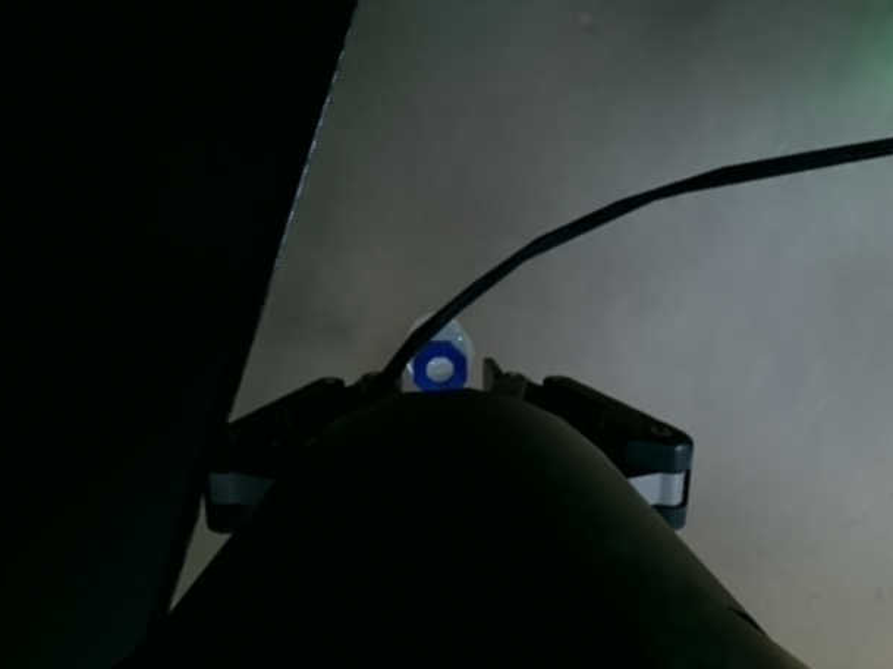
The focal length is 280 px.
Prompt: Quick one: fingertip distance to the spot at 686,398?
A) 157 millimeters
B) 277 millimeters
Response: B

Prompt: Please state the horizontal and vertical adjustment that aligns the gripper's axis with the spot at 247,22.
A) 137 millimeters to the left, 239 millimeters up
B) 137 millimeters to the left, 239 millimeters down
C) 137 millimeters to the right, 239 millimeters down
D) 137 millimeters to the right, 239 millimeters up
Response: A

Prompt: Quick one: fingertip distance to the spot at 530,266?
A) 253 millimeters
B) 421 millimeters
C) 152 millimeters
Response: C

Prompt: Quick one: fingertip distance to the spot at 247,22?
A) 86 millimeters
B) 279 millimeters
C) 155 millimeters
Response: B

